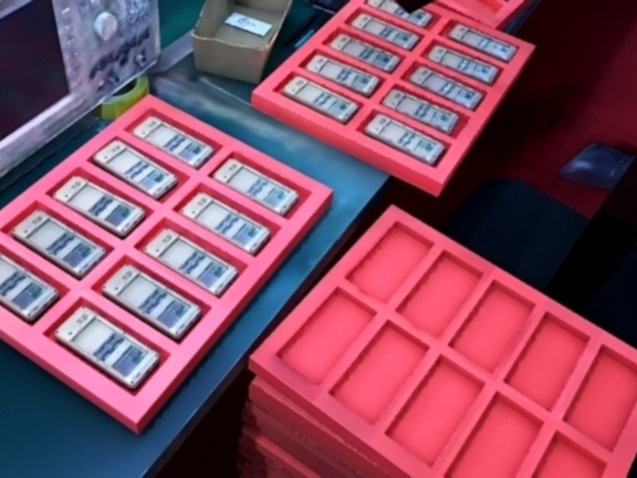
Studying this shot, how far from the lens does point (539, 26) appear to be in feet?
8.519

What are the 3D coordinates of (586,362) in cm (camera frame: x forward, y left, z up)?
(85.4, -32.3, -14.9)

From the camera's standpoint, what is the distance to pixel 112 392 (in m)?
0.713

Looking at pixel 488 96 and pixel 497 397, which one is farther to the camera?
pixel 488 96

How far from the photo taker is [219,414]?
1.484 m

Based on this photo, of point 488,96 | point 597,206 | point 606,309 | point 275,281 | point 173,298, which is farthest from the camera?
point 597,206

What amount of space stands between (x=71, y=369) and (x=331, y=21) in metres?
0.738

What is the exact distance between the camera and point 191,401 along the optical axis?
75.0 centimetres

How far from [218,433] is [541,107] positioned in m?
1.504

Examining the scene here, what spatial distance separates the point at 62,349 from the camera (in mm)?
736

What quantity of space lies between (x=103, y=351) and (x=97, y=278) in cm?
9.5

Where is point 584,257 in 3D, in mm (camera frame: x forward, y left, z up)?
(1253, -470, -32)

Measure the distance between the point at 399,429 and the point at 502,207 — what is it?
0.973 meters

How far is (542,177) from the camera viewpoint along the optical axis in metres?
2.082

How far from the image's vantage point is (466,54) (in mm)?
1176

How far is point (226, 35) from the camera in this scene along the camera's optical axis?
116.0 cm

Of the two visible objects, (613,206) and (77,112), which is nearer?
(77,112)
